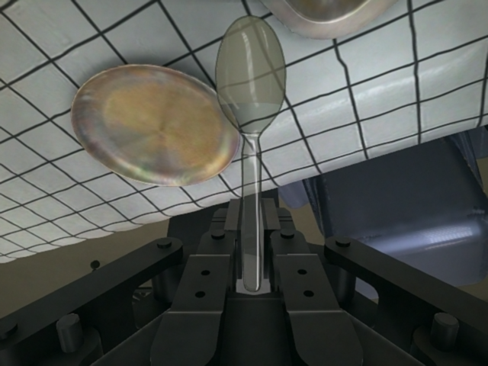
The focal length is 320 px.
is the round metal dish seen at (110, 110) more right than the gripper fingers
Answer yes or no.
no

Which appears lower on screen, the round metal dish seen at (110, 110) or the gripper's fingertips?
the gripper's fingertips

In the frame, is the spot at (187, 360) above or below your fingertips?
below

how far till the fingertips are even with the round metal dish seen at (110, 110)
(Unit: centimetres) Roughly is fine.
12 centimetres

